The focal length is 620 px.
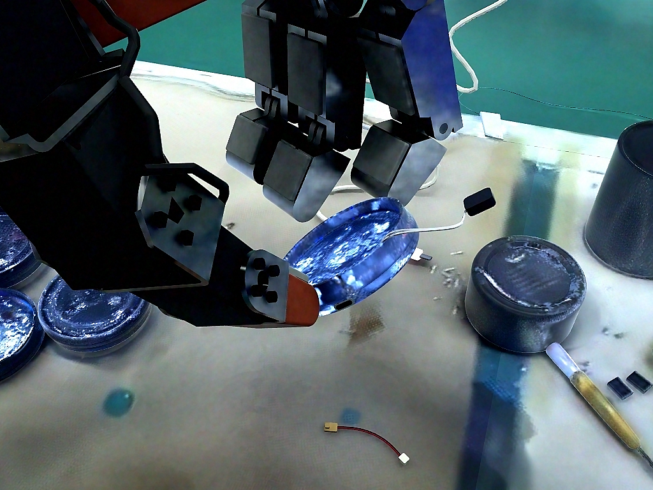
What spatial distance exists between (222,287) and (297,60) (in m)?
0.143

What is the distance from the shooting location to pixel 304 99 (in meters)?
0.288

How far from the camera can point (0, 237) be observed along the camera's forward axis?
0.404 meters

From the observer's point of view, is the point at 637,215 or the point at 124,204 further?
the point at 637,215

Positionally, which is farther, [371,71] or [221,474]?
[221,474]

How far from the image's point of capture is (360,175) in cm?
29.1

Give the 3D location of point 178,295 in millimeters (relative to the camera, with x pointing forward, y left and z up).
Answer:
(182, 44, -15)

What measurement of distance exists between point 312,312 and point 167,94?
388mm

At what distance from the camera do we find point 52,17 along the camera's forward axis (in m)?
0.137

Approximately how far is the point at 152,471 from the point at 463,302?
202 mm

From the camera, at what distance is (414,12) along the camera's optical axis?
0.783 ft

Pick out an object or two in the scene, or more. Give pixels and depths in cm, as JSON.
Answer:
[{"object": "small black block", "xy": [621, 385], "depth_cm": 33.6}, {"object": "short dark cylinder", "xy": [534, 300], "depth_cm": 34.1}, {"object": "white cord", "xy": [499, 4], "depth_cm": 41.7}, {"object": "yellow screwdriver", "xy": [564, 357], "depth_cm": 34.2}]

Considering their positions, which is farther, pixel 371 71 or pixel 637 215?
pixel 637 215

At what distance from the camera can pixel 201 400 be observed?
1.117 ft

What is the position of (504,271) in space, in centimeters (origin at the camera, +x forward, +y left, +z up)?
(35.6, -10.3, -1.5)

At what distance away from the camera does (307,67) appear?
278 millimetres

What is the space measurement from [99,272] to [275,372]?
0.673 ft

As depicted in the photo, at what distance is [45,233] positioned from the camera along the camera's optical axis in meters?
0.155
